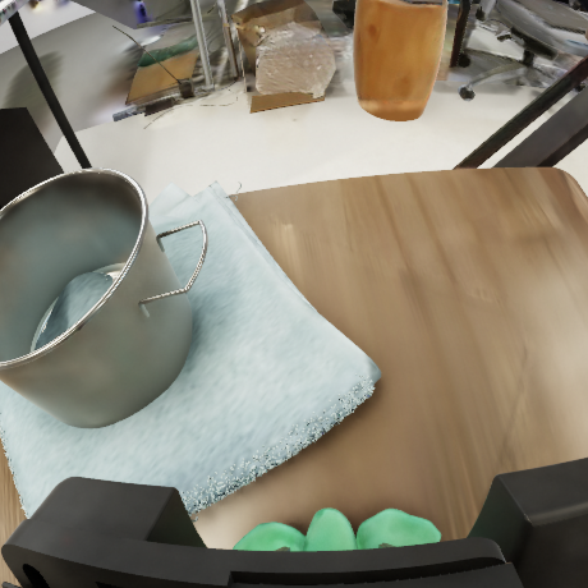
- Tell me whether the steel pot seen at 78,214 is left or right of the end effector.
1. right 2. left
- 2
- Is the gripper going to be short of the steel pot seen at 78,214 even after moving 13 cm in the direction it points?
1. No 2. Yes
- 1
